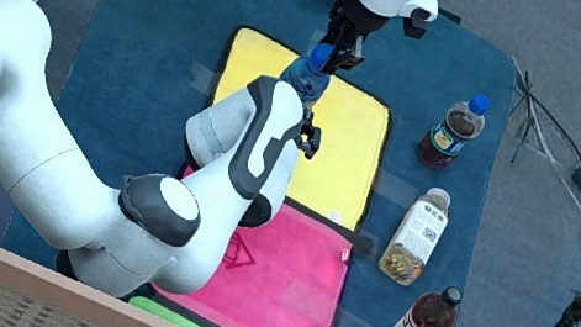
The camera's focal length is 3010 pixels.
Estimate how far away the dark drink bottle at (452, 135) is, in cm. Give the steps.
Actual size ≈ 5.3 cm
Endpoints: (439, 123), (463, 146)
Size in pixels = √((463 - 439)² + (146 - 123)²) = 33 px
Depth = focal length · actual size / size in pixels = 3010 · 5.3 / 33 = 483.4 cm
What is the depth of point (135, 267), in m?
3.95
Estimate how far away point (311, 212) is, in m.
4.61
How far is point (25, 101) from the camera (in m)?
3.90
